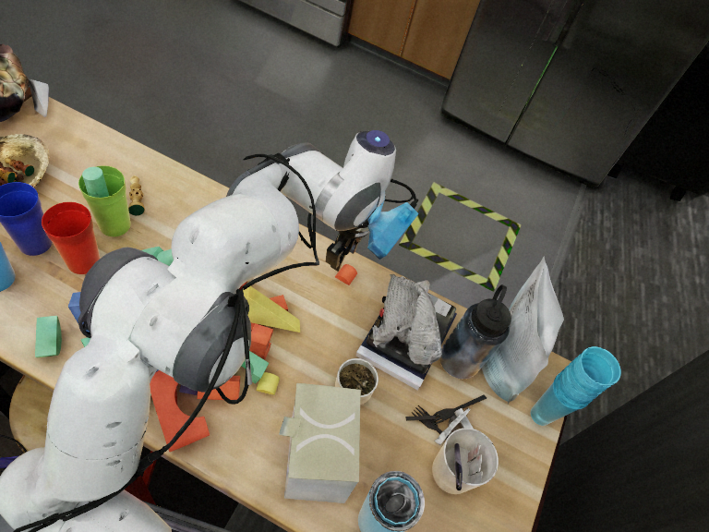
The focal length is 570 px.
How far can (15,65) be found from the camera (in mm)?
1359

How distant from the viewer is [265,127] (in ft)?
9.46

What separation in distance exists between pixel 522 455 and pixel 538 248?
175.3 centimetres

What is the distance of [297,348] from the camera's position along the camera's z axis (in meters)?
1.20

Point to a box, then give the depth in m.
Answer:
(330, 474), 0.915 m

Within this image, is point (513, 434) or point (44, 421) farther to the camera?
point (44, 421)

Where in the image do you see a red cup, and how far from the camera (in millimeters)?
(58, 221), 1151 millimeters

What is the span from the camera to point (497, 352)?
3.803ft

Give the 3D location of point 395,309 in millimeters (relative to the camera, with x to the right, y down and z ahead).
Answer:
(83, 88, 1152)

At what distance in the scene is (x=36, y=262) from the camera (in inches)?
47.74

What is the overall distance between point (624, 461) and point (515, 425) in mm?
385

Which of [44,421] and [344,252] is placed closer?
[344,252]

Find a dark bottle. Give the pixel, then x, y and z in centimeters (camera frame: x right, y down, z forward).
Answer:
[460, 358], at (21.3, 18.7, 115.5)

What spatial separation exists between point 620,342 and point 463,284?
2.406 ft

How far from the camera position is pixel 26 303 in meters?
1.16

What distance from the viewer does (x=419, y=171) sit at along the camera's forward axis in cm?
290.3

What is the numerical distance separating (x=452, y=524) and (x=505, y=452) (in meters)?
0.18

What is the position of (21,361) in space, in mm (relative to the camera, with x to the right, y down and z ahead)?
(-635, 182, 1093)

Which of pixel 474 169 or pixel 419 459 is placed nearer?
pixel 419 459

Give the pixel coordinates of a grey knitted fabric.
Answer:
[405,321]

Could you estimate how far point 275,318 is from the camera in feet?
3.85
